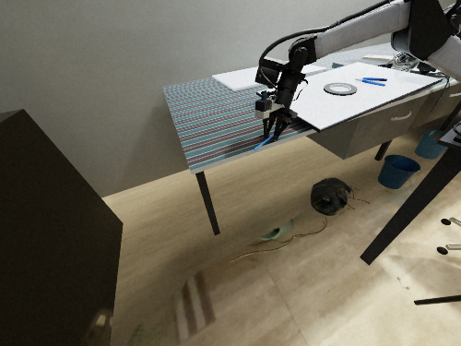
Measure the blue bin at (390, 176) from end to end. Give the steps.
Actual span ≈ 26.0 cm
Endpoints: (393, 189), (405, 156)
Span in pixels = √((405 - 393)² + (189 - 156)²) = 35 px
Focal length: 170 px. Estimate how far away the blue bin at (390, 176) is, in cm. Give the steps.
Depth = focal length × actual span / span in pixels = 170 × 26.0 / 35 = 126.3 cm
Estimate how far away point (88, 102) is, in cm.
113.2
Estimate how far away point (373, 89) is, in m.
0.689
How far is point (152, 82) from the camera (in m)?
1.214
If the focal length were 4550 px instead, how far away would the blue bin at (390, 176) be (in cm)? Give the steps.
Depth = focal length × actual span / span in pixels = 4550 × 26.0 / 35 = 3380.0 cm
